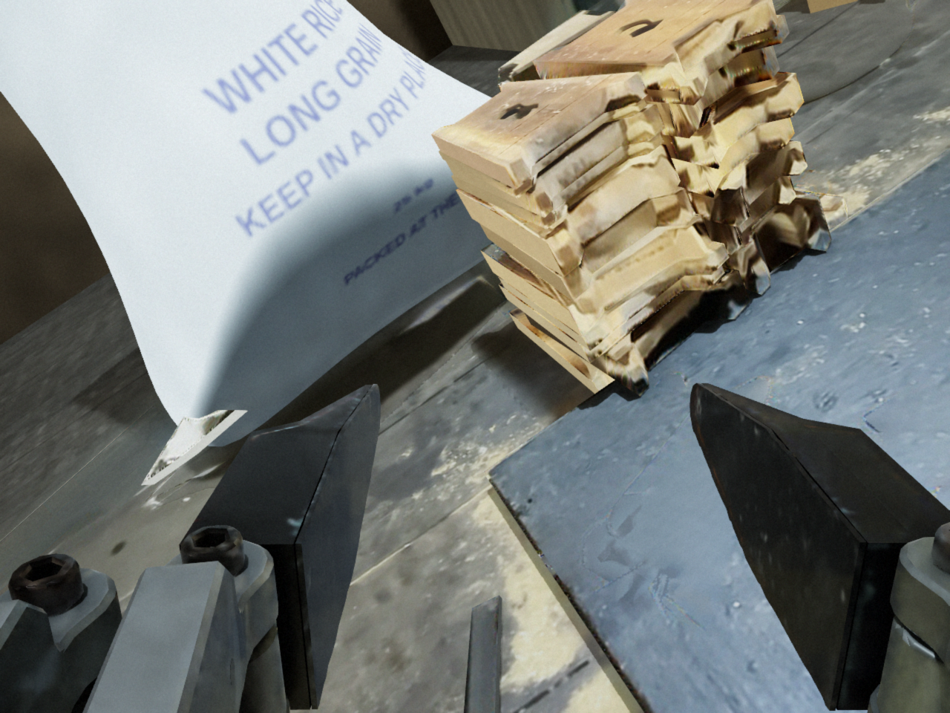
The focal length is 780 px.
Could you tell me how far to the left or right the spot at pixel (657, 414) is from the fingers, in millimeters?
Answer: That's 115 mm to the right.
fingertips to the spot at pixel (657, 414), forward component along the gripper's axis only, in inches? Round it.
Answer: Around 15 in forward.
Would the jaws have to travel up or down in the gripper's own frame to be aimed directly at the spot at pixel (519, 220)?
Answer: In the gripper frame, the vertical direction toward the spot at pixel (519, 220) is down.
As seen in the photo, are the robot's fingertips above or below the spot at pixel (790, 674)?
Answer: The robot's fingertips appear above the spot at pixel (790, 674) in the photo.
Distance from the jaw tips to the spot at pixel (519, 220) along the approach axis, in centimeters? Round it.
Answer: Estimated 43 cm.
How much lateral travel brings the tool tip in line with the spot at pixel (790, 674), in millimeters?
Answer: 136 mm to the right to line up with the spot at pixel (790, 674).
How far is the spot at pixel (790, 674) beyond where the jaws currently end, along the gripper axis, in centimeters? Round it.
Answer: 17 cm more.
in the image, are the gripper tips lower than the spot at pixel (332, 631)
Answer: No.
